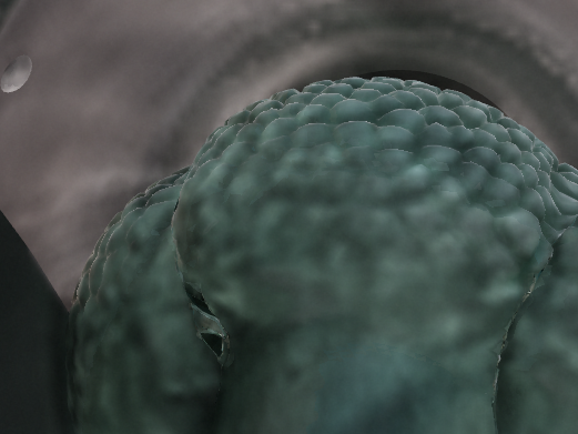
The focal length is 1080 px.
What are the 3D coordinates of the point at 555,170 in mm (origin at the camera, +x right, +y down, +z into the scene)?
(21, -4, 85)

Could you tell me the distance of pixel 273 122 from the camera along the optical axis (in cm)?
8.0

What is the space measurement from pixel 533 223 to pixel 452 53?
0.052 metres

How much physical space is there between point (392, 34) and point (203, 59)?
0.070ft

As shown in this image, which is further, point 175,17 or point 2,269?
point 175,17

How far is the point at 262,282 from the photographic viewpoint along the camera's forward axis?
0.074 metres

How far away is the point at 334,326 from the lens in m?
0.072

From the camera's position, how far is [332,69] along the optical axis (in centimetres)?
12.5

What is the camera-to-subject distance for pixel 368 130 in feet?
0.250

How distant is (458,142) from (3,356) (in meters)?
0.035

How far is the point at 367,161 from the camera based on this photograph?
0.074 m

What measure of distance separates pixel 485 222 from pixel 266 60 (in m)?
0.056

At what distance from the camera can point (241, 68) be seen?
0.407 feet

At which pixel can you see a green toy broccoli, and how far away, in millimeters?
(233, 389), 77 millimeters

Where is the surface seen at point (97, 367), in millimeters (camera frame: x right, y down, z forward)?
(-15, 11, 83)

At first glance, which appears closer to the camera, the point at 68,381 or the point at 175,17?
the point at 68,381

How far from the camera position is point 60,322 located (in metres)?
0.088
